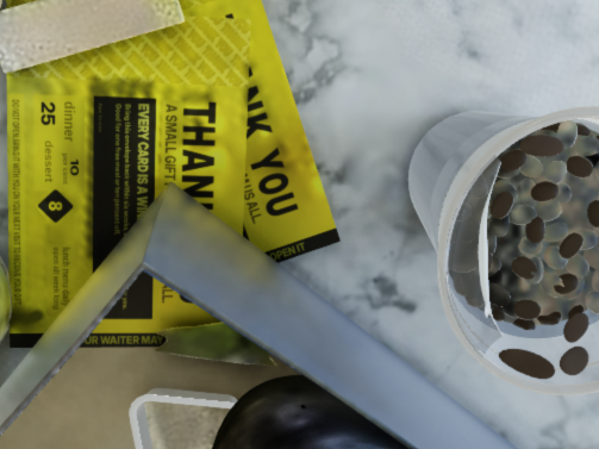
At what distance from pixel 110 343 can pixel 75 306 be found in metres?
0.067

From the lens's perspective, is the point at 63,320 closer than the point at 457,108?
Yes

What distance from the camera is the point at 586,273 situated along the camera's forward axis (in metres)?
0.282

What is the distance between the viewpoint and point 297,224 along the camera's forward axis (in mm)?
362

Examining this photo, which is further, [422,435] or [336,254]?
[336,254]

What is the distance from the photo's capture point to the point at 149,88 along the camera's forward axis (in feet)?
1.113

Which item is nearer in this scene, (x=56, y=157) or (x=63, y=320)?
(x=63, y=320)

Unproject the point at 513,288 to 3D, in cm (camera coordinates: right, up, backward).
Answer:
(8.1, -2.4, -28.7)

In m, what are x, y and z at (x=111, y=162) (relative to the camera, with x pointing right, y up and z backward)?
(-0.083, 0.028, -0.347)

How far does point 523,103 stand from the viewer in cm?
35.5

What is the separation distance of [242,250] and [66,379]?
10.9 centimetres

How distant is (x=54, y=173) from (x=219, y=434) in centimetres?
13.4

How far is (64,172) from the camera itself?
0.347 metres

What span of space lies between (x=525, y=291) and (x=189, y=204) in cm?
14.7

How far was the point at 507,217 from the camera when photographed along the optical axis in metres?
0.274

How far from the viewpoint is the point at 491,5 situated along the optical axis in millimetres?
341

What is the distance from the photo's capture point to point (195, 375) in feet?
1.240

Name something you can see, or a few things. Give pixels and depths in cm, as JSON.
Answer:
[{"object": "off-white block", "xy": [150, 4], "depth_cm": 31.3}]
